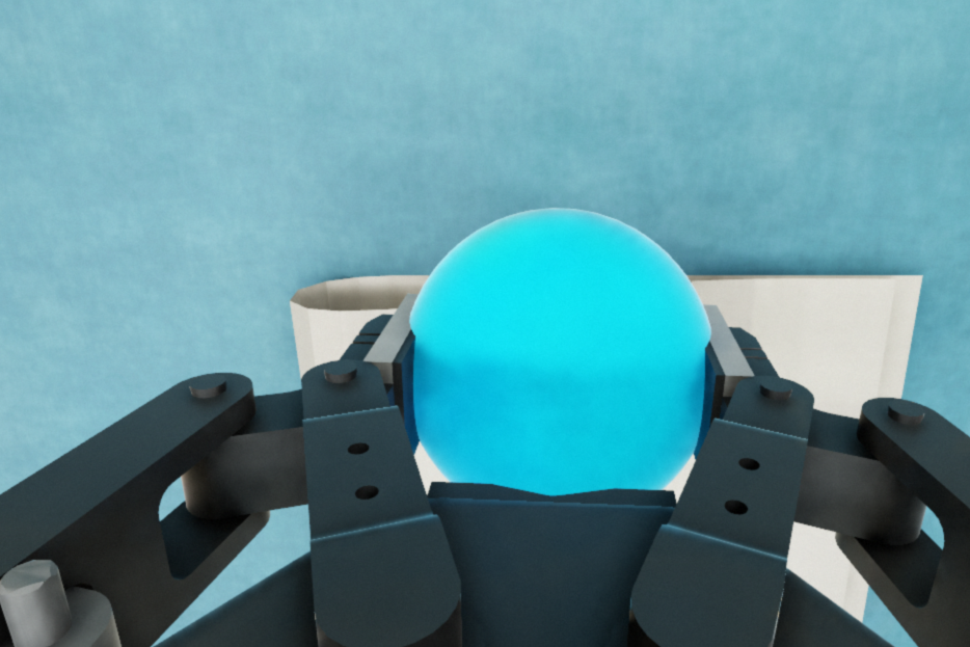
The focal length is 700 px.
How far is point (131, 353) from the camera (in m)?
0.27
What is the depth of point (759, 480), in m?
0.08
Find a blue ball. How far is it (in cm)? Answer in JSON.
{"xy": [559, 392], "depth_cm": 11.4}
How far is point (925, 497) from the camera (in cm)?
9.3
